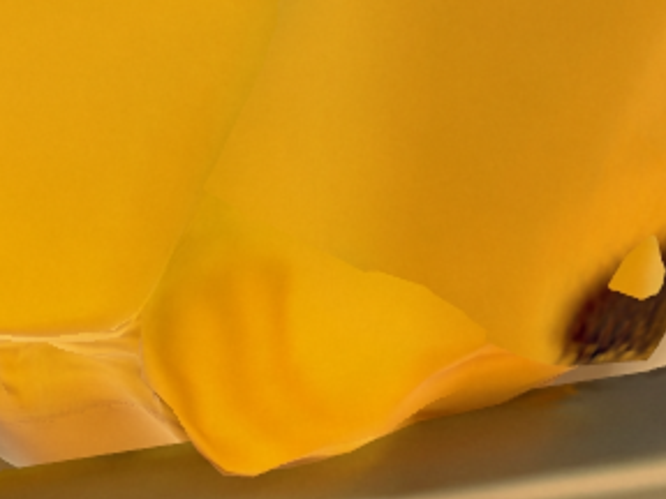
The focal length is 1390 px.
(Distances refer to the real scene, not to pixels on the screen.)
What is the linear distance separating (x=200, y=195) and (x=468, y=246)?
0.029m

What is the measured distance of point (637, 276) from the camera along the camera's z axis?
133 mm

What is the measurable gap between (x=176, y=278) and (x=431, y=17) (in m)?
0.037

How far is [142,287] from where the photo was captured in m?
0.134

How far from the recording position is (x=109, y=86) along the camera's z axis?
0.432 ft

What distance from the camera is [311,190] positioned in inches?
5.38

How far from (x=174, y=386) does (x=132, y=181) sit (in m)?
0.021

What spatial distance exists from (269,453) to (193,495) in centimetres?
1.4

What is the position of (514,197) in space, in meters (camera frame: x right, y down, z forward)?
(0.017, -0.005, 0.128)

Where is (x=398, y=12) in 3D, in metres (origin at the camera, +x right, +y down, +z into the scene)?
(0.007, -0.024, 0.139)

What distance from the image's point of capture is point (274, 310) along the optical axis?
0.138 meters

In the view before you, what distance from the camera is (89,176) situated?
12.9 cm

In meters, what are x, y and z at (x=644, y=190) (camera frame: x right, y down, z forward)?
(0.030, -0.006, 0.134)

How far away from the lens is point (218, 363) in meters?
0.136

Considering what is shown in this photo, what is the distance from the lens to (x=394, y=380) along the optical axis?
0.420 feet

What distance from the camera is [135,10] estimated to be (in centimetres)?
13.4
